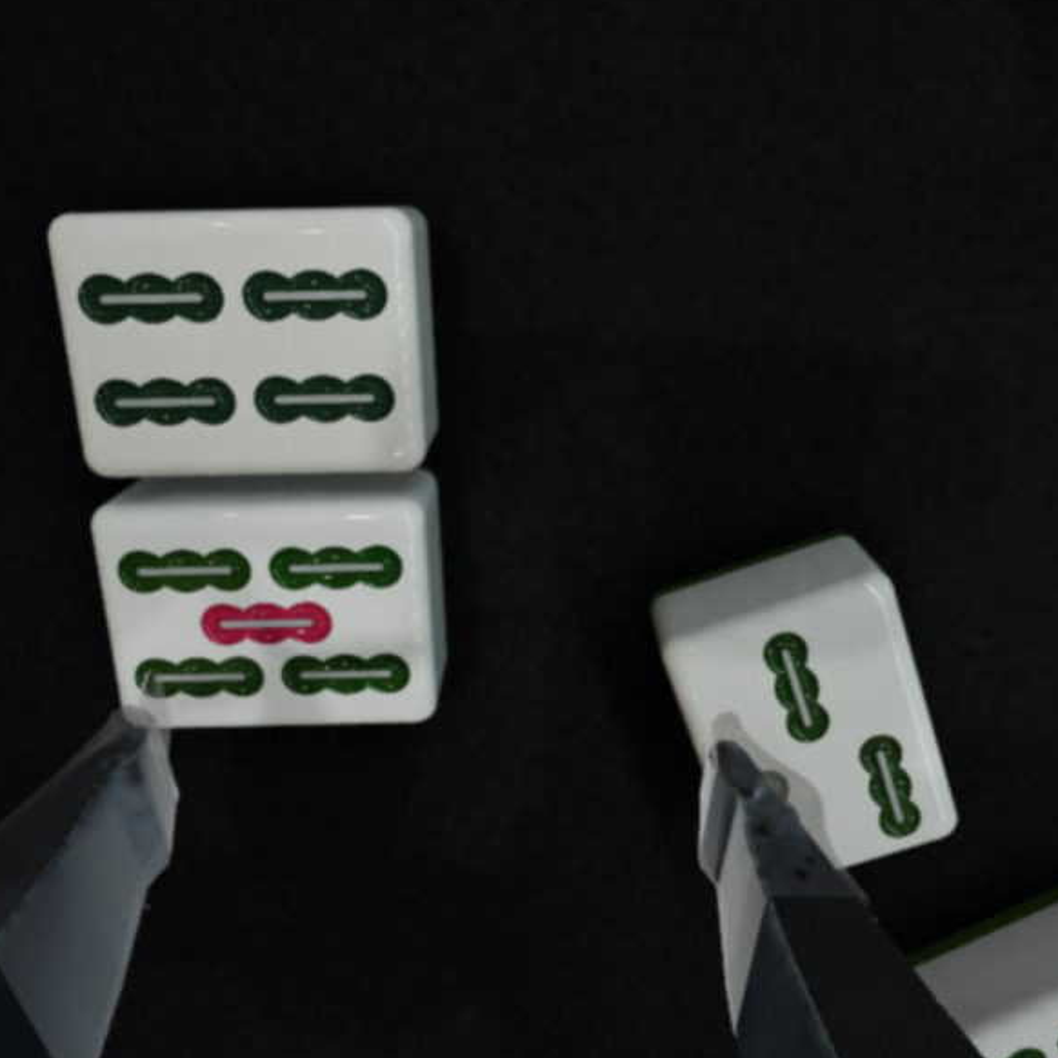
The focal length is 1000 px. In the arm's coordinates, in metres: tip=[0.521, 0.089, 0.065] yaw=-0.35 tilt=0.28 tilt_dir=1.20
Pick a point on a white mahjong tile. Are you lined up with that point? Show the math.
White mahjong tile: pixel (282, 384)
Spot straight below the gripper: (481, 590)
Offset right in the picture ~ -0.024 m
Offset up in the picture ~ 0.036 m
Picture right, in the arm's axes = (cos(yaw), sin(yaw)) = (cos(-0.35), sin(-0.35)) = (0.939, -0.343)
Picture up, in the arm's axes = (-sin(yaw), cos(yaw)) = (0.343, 0.939)
Move = offset right * picture right + offset up * picture up = -0.024 * (0.939, -0.343) + 0.036 * (0.343, 0.939) = (-0.010, 0.042) m
Target = tip + move = (0.521, 0.089) + (-0.010, 0.042) = (0.511, 0.131) m
Length of the move = sqrt((-0.010)**2 + 0.042**2) = 0.043 m
Lined up (within 0.02 m)? 0.043 >= 0.02, so no
